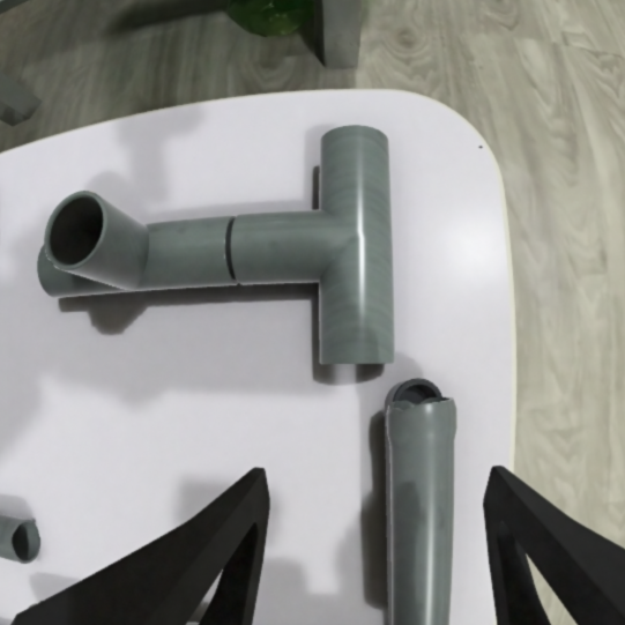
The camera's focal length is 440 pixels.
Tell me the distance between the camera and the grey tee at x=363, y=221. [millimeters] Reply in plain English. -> That's 173 mm.
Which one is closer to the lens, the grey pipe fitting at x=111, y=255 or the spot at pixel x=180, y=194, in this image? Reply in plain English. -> Going with the grey pipe fitting at x=111, y=255.
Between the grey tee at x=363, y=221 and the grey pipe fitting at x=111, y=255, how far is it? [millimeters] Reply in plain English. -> My estimate is 100 mm.
